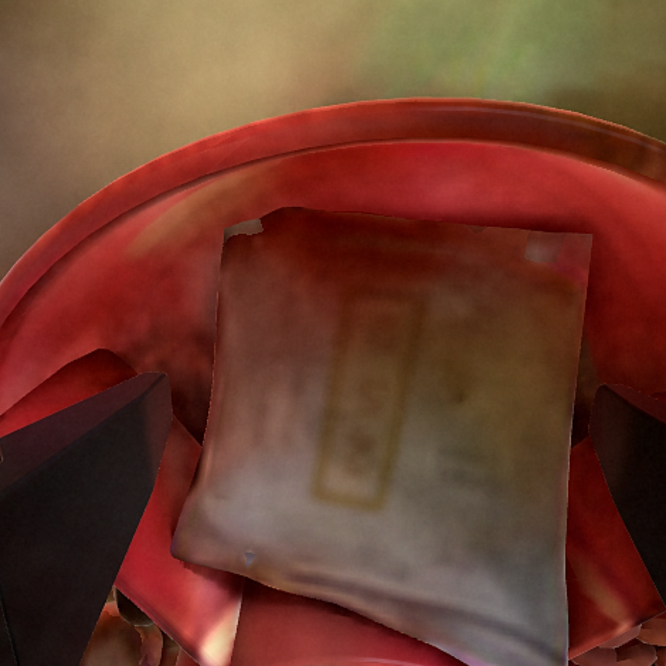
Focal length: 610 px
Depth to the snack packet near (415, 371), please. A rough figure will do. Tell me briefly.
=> The snack packet near (415, 371) appears at a camera distance of 11 cm.
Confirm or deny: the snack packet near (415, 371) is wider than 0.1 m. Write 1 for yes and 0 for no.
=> 0
